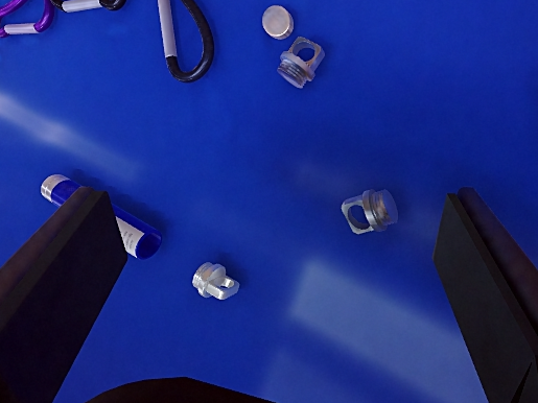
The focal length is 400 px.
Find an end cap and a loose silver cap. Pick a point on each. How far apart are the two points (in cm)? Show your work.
End cap: pixel (293, 64), depth: about 12.3 cm
Loose silver cap: pixel (376, 203), depth: about 11.5 cm
Offset across the image: about 4.9 cm
Depth offset = 12.3 - 11.5 = 0.8 cm
Straight-line distance = sqrt(offset across the image^2 + depth offset^2) = sqrt(4.9^2 + 0.8^2) = 5.0 cm
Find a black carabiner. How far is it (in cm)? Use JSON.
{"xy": [170, 48], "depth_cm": 15.2}
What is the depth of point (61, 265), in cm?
7.5
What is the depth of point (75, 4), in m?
0.17
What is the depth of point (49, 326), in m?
0.07
